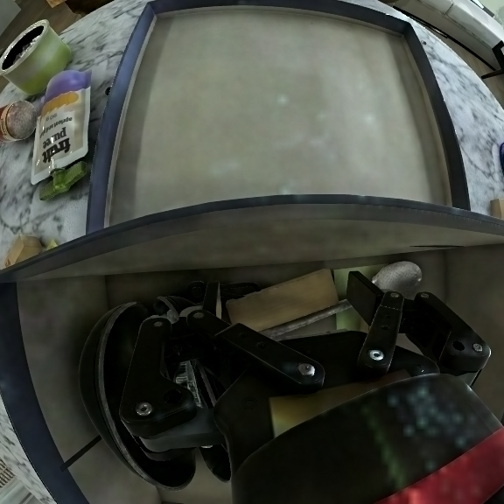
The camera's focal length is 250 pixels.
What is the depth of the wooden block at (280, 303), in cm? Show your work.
True size ≈ 7.6 cm
Endpoints: (230, 320), (335, 285)
Size in pixels = sqrt((335 - 230)^2 + (320 - 285)^2) = 111 px
Distance from the camera = focal length * true size / size in pixels = 250 * 7.6 / 111 = 17.1 cm
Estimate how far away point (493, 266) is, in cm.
12.0
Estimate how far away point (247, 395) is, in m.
0.068
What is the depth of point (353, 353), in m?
0.082
